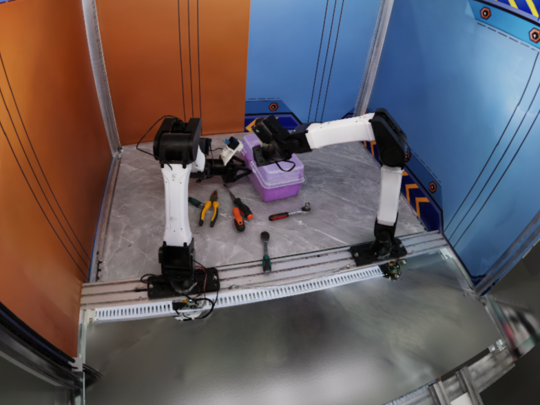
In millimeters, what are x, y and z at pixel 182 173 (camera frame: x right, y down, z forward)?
(-192, -64, 624)

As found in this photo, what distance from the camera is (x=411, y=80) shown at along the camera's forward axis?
1.042m

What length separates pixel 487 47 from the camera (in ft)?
2.157

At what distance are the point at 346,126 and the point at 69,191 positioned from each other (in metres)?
0.774

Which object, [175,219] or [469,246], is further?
[469,246]

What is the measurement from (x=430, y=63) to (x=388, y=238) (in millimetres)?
696

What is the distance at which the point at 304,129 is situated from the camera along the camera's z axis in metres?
0.741

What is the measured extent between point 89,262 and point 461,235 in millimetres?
1261

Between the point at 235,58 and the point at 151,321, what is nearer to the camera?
the point at 151,321

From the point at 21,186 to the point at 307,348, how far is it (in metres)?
0.756

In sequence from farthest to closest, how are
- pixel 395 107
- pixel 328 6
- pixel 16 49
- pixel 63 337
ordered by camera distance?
pixel 395 107, pixel 328 6, pixel 63 337, pixel 16 49

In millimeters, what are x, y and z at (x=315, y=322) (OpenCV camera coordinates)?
(119, 306, 708)

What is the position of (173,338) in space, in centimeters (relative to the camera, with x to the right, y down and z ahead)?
(-23.7, 33.0, 63.9)

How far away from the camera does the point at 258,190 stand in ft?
3.386

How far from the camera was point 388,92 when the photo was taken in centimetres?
120.6

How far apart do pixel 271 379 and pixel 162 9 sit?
4.130 feet

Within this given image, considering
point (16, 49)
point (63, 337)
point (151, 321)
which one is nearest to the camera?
point (16, 49)

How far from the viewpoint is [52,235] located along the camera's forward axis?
588 millimetres

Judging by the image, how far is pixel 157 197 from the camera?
0.999m

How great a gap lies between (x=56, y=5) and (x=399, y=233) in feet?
4.302

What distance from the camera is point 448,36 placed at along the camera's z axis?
2.602ft

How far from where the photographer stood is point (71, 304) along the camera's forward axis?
0.620m
